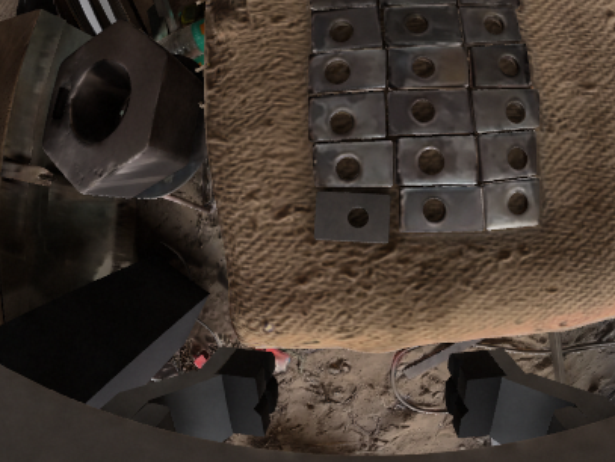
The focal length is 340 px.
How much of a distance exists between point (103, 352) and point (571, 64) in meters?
0.533

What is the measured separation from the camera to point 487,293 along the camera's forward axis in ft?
0.517

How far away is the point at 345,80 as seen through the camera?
0.168 meters

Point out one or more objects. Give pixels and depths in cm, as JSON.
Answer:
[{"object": "punched plate", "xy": [451, 117], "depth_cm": 15.3}, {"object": "dark hexagonal block", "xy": [91, 112], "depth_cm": 28.3}]

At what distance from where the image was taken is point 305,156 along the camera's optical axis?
7.04 inches

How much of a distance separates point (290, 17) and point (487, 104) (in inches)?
4.65

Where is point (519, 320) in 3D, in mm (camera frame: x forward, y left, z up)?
(159, -116, -52)

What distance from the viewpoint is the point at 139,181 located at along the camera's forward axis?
296 millimetres

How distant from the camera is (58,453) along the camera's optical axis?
3.0 centimetres

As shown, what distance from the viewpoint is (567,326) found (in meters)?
0.157

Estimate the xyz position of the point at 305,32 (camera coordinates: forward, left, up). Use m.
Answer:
(0.168, 0.004, 0.110)

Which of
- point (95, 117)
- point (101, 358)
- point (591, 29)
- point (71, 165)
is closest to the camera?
point (591, 29)

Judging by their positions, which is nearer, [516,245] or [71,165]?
[516,245]

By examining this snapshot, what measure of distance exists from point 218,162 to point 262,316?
8.8 cm

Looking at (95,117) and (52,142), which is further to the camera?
(95,117)

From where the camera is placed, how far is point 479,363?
7.0 cm

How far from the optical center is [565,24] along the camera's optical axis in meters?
0.129

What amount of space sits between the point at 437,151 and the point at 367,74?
0.054m
